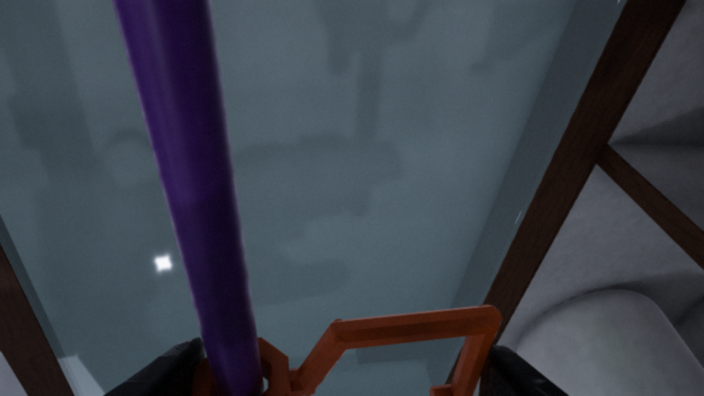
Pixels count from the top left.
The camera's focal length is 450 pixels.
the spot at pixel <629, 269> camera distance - 263 millimetres
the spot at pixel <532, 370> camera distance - 99 millimetres
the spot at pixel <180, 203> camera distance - 66 millimetres
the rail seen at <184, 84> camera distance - 55 millimetres
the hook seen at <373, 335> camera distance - 98 millimetres
